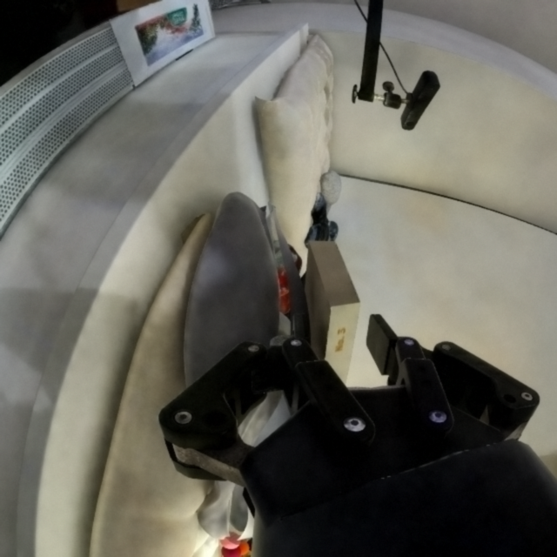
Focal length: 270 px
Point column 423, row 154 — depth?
66.6cm
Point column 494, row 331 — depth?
52.9cm
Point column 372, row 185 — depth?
77.8cm
